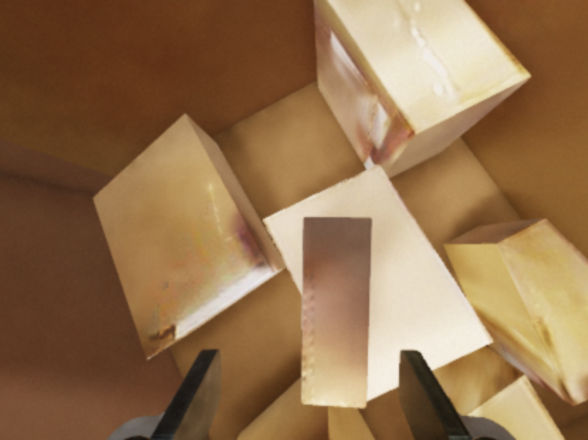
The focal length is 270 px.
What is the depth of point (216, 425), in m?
0.394
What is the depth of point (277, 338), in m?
0.408
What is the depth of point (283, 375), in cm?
39.9
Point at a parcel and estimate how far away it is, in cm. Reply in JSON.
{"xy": [343, 374], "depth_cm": 17.9}
